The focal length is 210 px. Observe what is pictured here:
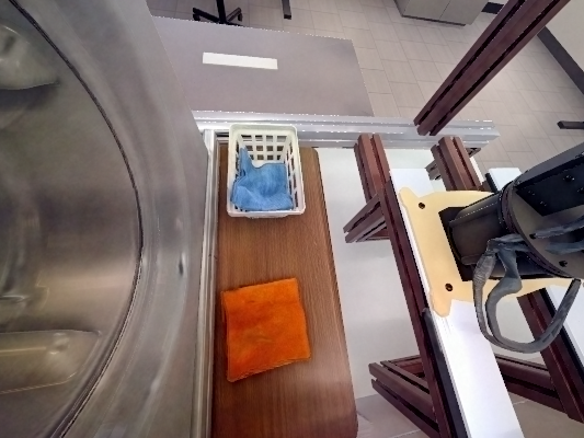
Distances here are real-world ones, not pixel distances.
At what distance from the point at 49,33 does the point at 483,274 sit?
0.34m

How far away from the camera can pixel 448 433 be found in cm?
20.4

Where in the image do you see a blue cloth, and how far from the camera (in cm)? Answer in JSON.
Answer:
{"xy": [268, 180], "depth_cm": 33.7}

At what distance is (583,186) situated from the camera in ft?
0.43

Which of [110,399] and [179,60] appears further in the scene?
[179,60]

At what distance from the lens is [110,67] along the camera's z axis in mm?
152

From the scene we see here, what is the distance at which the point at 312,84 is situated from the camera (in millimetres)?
640

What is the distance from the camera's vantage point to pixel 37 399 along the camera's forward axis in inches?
5.41

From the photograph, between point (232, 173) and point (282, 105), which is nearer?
point (232, 173)

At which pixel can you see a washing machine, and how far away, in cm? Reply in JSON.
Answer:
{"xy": [164, 137], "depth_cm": 19.5}

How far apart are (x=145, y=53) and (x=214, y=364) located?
12.25 inches

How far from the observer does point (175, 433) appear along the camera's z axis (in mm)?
179

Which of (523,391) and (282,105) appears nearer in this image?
(523,391)

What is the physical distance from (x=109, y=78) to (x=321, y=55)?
2.443 ft

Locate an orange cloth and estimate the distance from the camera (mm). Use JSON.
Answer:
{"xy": [255, 321], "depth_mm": 267}

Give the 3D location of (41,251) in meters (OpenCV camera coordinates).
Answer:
(-0.205, 0.026, 0.190)

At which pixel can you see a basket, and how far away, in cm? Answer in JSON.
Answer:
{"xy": [250, 128], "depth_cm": 32.1}

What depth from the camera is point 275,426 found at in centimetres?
24.1

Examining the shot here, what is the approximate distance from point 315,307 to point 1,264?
29.0 cm

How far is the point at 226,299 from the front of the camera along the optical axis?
0.894 ft

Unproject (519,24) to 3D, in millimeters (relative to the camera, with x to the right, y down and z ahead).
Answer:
(263, -223, 217)
